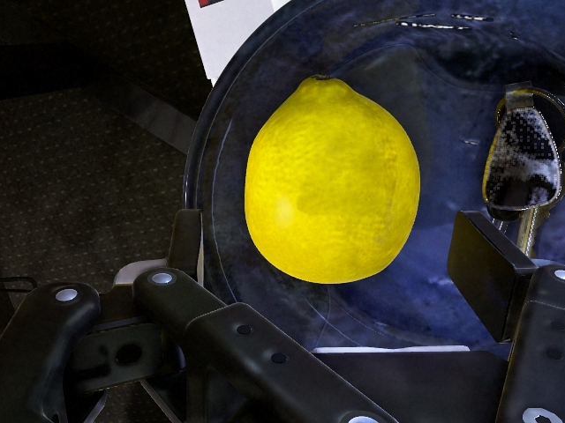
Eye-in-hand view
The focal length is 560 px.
So how far away from us is the lemon at column 333, row 176 in this picture? [cm] Roughly is fine.
about 18 centimetres
How much distance separates the camera from the spot at pixel column 335, row 140? [cm] Roughly is fine.
about 18 centimetres
quick q: the keychain at column 521, row 155 under 10 centimetres from the cam? Reply YES or NO.
NO
How distant is the keychain at column 521, row 155 from the lemon at column 333, row 176? [cm] Roughly is fine.
about 8 centimetres
